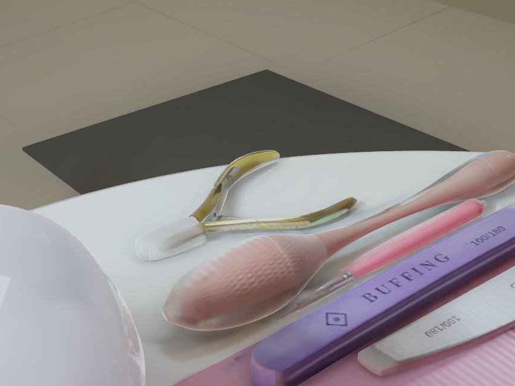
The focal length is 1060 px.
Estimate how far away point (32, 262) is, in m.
0.31
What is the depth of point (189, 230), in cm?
49.2
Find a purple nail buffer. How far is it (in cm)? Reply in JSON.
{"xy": [448, 265], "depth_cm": 45.6}
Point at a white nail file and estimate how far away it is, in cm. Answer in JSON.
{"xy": [431, 329], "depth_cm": 43.3}
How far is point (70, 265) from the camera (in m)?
0.31
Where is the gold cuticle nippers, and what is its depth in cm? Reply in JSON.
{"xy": [194, 232], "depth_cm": 49.1}
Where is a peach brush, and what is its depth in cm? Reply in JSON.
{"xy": [270, 282], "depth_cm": 43.4}
